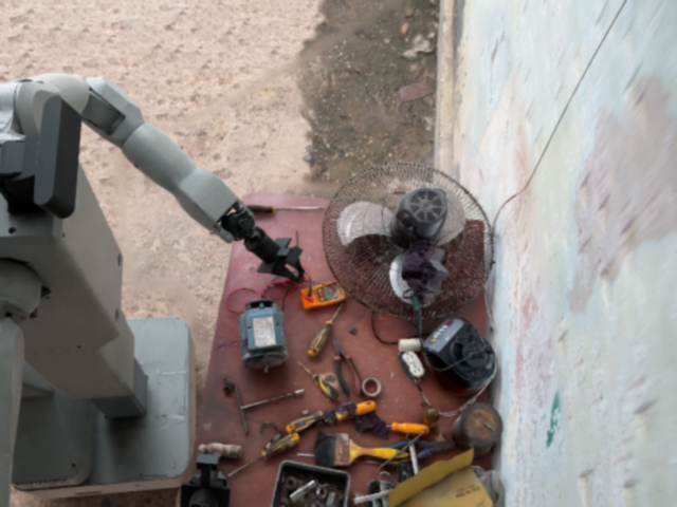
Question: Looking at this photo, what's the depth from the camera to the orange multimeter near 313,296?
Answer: approximately 1.71 m

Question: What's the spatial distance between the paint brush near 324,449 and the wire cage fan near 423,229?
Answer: approximately 0.56 m

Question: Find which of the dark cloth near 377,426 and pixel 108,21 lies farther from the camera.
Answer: pixel 108,21

